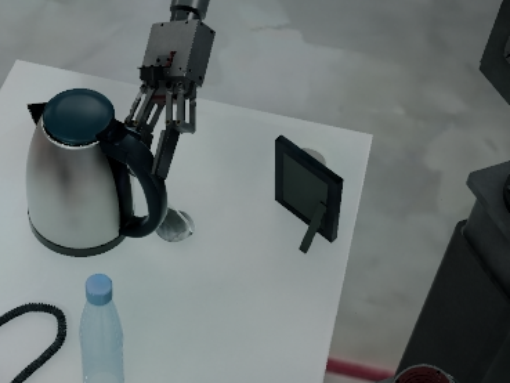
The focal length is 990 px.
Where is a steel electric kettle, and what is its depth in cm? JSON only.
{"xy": [82, 130], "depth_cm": 127.4}
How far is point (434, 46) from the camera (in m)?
2.86
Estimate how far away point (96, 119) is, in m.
1.28
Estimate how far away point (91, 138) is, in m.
1.27
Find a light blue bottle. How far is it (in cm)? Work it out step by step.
Position in the image: (94, 343)
Edges: (80, 349), (124, 349)
Size in pixels = 124 - 80 = 44 px
Real size ≈ 5.3 cm
Distance = focal length · real size / size in pixels = 990 · 5.3 / 44 = 119.2 cm
